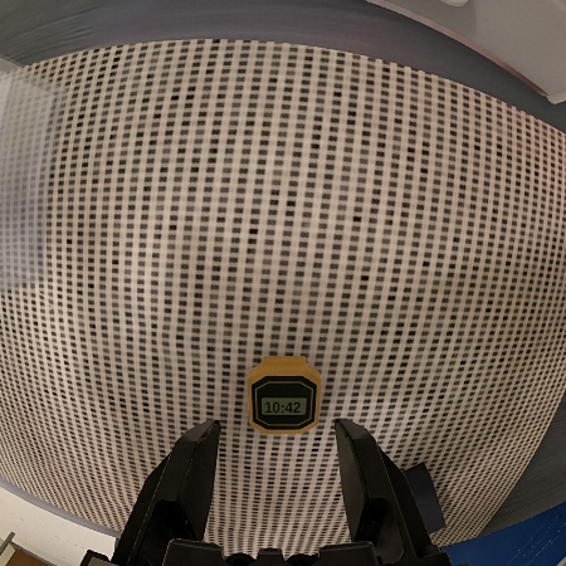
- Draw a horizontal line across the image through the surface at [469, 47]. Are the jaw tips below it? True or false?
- True.
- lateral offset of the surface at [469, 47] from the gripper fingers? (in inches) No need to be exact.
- Something like 4 in to the right.
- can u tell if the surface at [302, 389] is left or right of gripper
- The surface at [302, 389]? right.
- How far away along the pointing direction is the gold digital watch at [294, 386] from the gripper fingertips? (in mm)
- 9 mm along the approach axis.
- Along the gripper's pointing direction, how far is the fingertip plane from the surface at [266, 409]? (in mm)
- 9 mm in the pointing direction.
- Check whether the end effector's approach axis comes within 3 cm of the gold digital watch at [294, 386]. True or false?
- True.
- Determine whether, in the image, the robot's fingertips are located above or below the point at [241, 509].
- In the image, the robot's fingertips are above the point at [241, 509].
